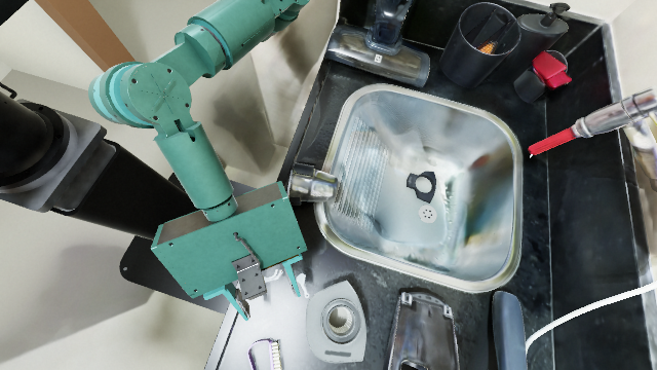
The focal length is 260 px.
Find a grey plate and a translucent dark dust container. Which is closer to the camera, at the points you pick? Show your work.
Grey plate: at (427, 197), depth: about 76.8 cm
Translucent dark dust container: at (421, 317), depth: about 42.6 cm
Compare the depths: 42.6 < 76.8
Answer: translucent dark dust container
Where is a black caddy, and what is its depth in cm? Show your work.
Position in the image: (462, 42)
Edge pixels: (456, 23), (498, 64)
Span in the image = sqrt((498 - 456)^2 + (64 - 23)^2) = 59 px
Real span: about 13.3 cm
Depth = focal length * real span / span in the image = 260 * 13.3 / 59 = 58.6 cm
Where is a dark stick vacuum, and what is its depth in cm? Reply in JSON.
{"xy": [401, 59], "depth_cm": 64.1}
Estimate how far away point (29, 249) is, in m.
1.296
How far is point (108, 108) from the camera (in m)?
0.233
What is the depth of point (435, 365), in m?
0.384
